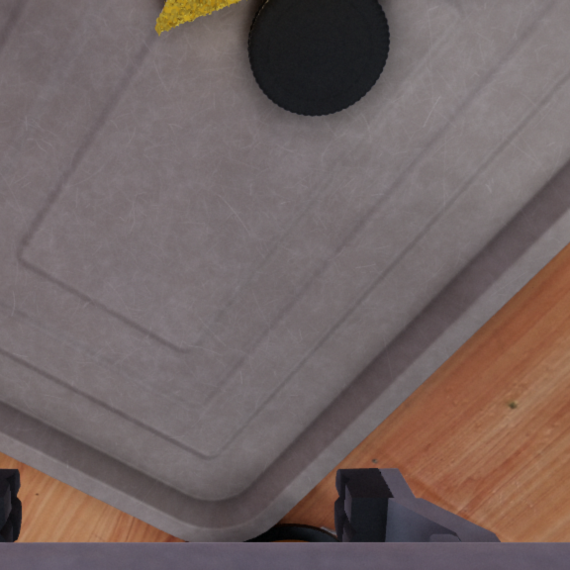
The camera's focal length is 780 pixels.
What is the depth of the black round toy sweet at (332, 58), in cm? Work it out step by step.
Physical size ≈ 4.7 cm
Edge pixels: (249, 58), (387, 58)
Apparent size = 387 − 249 = 138 px
Distance = focal length × physical size ÷ apparent size = 780 × 4.7 ÷ 138 = 26.6 cm
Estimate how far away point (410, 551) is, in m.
0.139
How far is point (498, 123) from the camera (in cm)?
28.3
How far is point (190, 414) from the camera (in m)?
0.357
